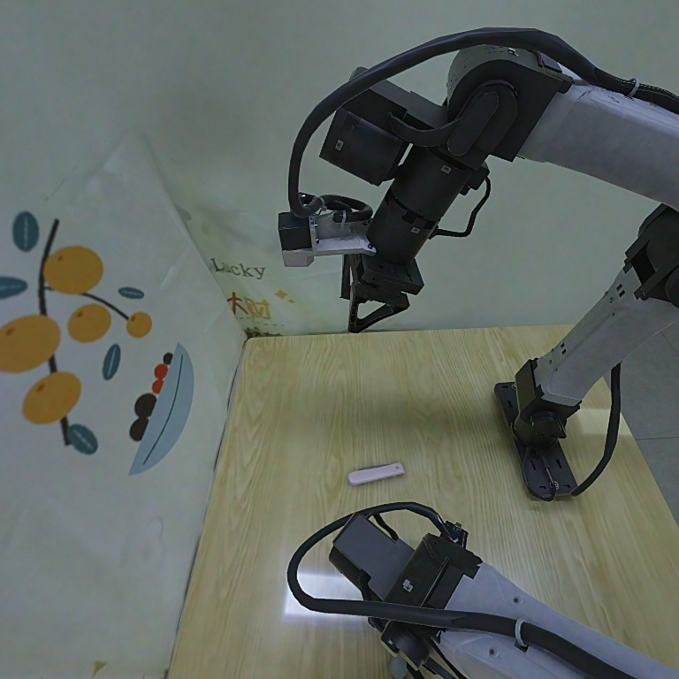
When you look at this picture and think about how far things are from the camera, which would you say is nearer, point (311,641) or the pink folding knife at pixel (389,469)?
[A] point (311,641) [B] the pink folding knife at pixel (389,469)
[A]
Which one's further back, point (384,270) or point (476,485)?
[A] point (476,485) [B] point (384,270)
[A]
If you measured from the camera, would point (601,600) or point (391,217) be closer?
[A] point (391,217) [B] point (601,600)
[A]
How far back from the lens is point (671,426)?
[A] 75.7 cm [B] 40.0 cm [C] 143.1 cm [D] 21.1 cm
[C]
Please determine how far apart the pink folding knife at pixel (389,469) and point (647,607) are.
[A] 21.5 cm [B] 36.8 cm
[B]
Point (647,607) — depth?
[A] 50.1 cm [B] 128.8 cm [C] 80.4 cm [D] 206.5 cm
[A]
